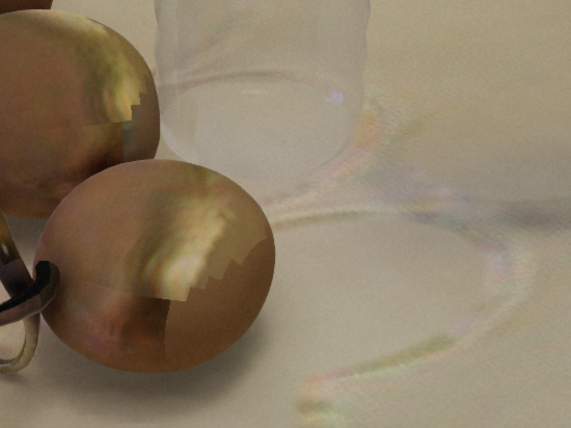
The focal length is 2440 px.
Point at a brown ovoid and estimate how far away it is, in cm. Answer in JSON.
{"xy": [152, 279], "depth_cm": 54.0}
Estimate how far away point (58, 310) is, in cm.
54.8
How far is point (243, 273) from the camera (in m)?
0.550
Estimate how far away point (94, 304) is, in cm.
54.2
